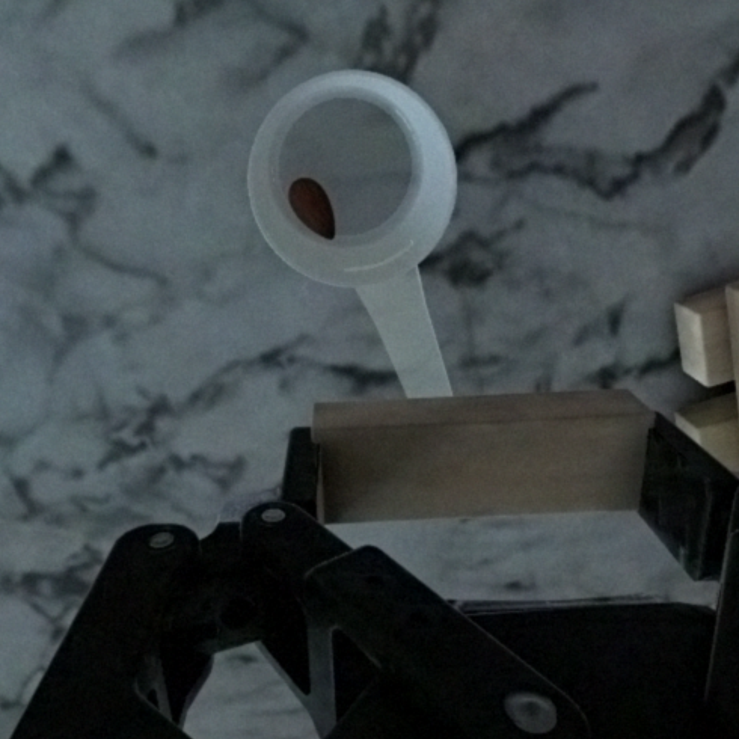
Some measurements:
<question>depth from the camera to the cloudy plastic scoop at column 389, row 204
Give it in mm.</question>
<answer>about 204mm</answer>
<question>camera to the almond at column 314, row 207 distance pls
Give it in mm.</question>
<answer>about 194mm</answer>
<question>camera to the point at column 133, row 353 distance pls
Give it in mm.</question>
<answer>about 215mm</answer>
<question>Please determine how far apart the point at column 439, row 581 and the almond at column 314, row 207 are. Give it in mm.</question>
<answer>about 143mm</answer>
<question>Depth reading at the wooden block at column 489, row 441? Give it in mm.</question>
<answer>about 151mm</answer>
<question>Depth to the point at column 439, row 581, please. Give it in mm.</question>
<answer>about 252mm</answer>
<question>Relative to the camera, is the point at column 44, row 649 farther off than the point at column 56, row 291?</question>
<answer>yep</answer>
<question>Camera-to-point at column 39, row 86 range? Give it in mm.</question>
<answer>about 187mm</answer>
